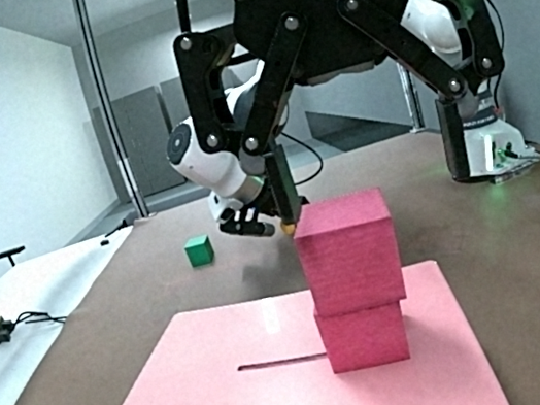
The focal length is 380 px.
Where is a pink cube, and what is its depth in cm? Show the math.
Pixel: (326, 243)
Edge pixels: (301, 265), (395, 241)
Size in pixels = sqrt((395 - 301)^2 + (265 - 241)^2) = 97 px
Physical size: about 5.9 cm
Distance from the camera = focal length * physical size / size in pixels = 380 * 5.9 / 97 = 23.1 cm
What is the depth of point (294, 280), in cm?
63.2
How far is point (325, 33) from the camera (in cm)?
15.5
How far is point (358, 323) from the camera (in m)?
0.24
